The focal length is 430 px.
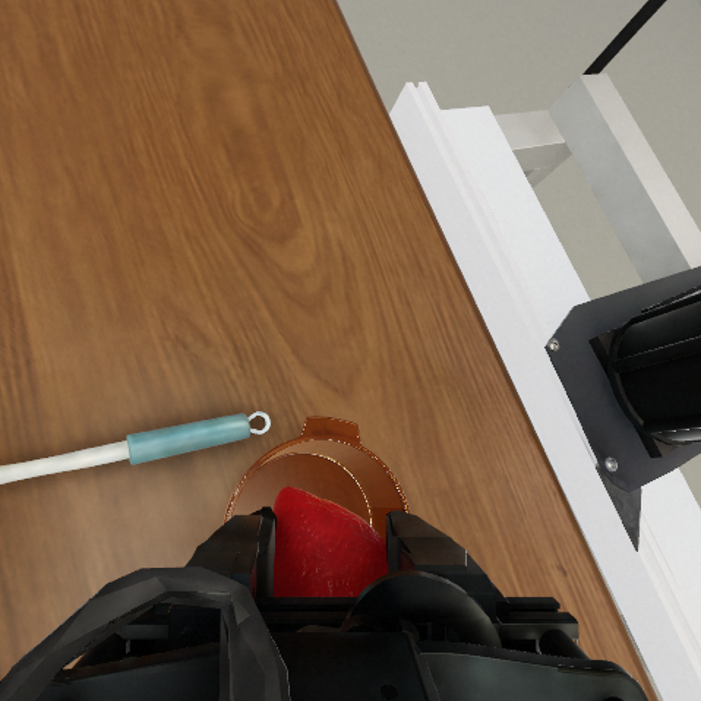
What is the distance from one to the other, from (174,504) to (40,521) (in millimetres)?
56

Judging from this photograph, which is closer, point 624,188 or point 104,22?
point 104,22

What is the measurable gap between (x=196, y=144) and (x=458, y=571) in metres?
0.274

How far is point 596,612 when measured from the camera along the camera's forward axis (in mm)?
264

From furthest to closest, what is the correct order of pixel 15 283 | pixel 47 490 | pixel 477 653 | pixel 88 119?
pixel 88 119
pixel 15 283
pixel 47 490
pixel 477 653

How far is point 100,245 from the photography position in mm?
224

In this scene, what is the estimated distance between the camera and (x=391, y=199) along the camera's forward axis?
1.003 ft

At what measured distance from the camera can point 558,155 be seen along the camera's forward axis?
47.4 centimetres

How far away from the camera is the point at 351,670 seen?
6.2 cm

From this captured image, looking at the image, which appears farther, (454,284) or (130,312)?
(454,284)

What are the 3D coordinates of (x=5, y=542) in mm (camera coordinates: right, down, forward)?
(-148, 82, 173)

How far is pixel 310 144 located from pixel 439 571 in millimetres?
283

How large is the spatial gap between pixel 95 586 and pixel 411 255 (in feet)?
0.839

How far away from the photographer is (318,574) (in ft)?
0.374

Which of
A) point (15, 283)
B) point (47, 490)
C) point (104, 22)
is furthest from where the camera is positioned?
point (104, 22)

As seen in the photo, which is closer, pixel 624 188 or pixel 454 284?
pixel 454 284

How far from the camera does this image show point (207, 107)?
27.5 centimetres

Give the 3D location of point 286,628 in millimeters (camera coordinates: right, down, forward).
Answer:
(-13, 55, 84)

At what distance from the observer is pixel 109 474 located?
0.636 feet

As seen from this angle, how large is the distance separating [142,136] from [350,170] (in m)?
0.133

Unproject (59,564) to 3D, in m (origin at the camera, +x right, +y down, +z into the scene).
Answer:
(-0.127, 0.093, 0.177)

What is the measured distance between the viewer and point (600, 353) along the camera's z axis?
0.304 m

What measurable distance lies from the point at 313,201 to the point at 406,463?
6.90 inches
